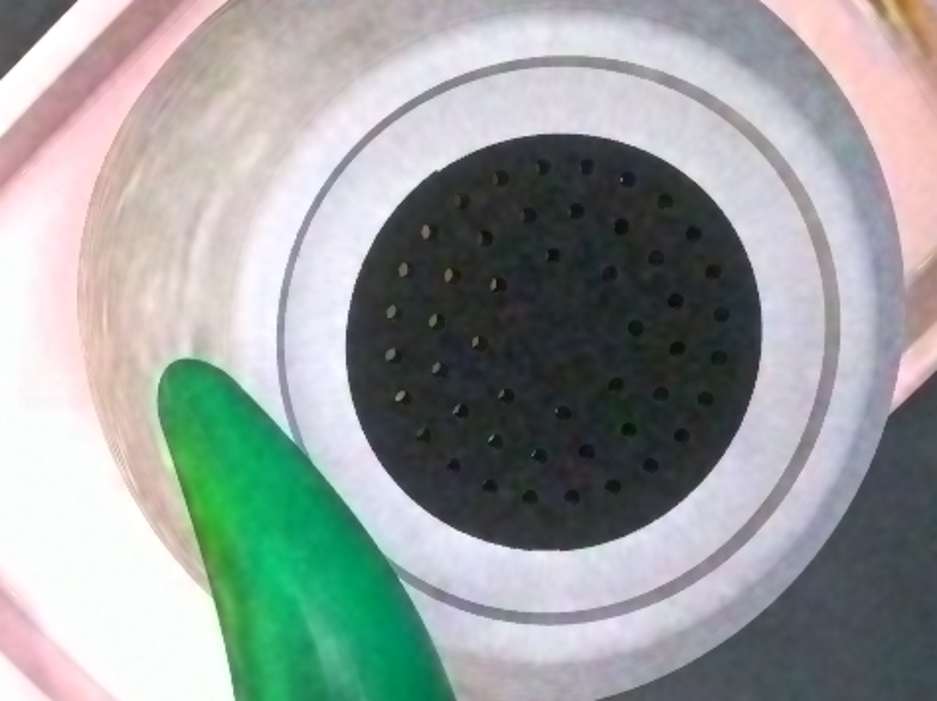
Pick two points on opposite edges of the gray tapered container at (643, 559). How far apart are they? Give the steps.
Physical span ~ 10.3 cm
Opposite edges: (120, 127), (869, 465)
Span in the image = sqrt((869 - 120)**2 + (465 - 127)**2) = 822 px
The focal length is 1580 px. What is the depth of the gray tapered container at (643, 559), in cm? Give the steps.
Depth = focal length * physical span / span in the image = 1580 * 10.3 / 822 = 19.8 cm
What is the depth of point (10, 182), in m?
0.283
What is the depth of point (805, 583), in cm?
30.6
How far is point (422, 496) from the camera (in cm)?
18.5
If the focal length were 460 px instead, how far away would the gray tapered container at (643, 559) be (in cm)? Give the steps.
Depth = focal length * physical span / span in the image = 460 * 10.3 / 822 = 5.8 cm
